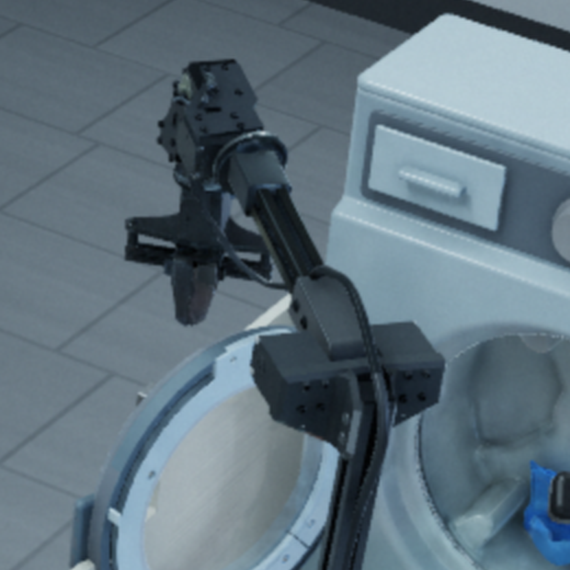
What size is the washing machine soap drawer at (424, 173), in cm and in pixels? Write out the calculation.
Actual size ≈ 10.0 cm
Endpoints: (373, 156), (502, 199)
Apparent size = √((502 − 373)² + (199 − 156)²) = 136 px
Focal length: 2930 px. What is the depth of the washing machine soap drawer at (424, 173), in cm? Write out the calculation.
Depth = focal length × actual size / apparent size = 2930 × 10.0 / 136 = 215.4 cm
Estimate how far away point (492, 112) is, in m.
2.005
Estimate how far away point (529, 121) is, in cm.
200.0
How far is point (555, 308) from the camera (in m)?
2.020
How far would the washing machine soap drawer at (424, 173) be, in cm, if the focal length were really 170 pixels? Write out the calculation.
Depth = focal length × actual size / apparent size = 170 × 10.0 / 136 = 12.5 cm
